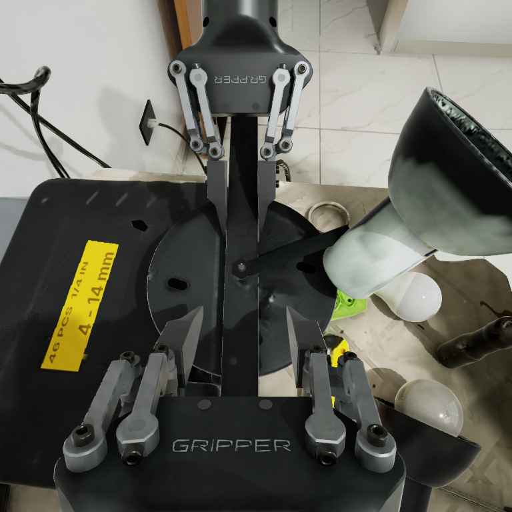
Moving forward 400 millimetres along where it's aimed, does the hand stay short of the tape roll at (317, 205)? Write 1 for yes and 0 for no. -> 0
In gripper coordinates, how is the small cylinder at (501, 333) offset from the fingertips? Give it in mm. -> right 222; down 63; forward 77
Should the jaws be shifted right to match up with the tape roll at (317, 205)? Write 1 for yes and 0 for no. -> 1
Should the end effector go left or right so it's aligned with the black cable at (31, 88)? -> left
side-to-side offset of point (321, 223) from fingertips
Give it in mm. -> right 100
Is point (218, 176) located on the left relative to the gripper in this image? Write 1 for yes and 0 for no. -> 1
Is point (452, 487) located on the left relative to the gripper in this image? Write 1 for yes and 0 for no. -> 0
